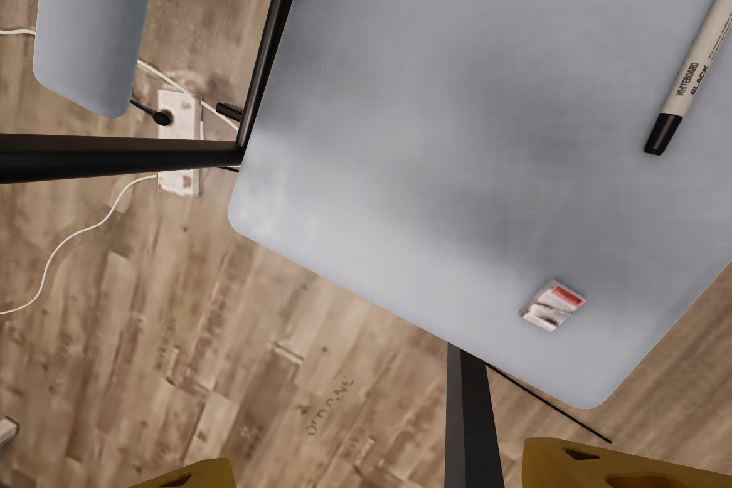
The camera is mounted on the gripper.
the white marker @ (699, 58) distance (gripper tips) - 15.4 inches.
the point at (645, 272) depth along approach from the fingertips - 11.1 inches.
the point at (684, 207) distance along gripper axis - 11.0 inches.
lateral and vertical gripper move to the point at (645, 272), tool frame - Right by 10.4 inches; down by 2.1 inches.
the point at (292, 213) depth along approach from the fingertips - 14.2 inches.
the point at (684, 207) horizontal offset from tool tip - Right by 11.0 inches.
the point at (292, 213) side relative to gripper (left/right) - Left.
